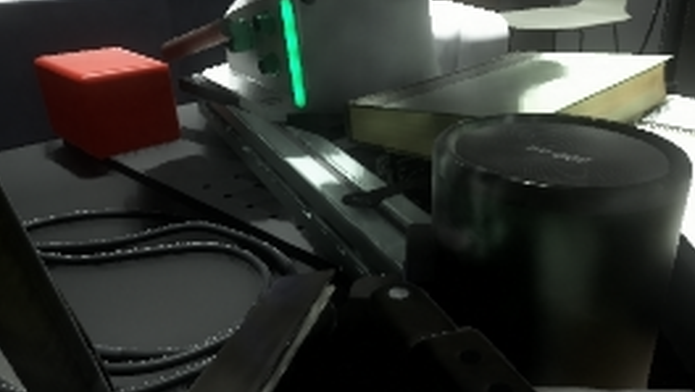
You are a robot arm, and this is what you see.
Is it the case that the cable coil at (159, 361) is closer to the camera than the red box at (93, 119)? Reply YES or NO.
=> YES
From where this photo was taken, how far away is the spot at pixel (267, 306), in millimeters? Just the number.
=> 112
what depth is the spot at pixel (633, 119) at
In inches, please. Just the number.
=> 15.8
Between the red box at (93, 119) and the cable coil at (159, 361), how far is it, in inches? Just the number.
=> 11.1
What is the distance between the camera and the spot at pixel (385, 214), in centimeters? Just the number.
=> 31.9
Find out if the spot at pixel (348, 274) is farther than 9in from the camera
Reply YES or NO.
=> YES
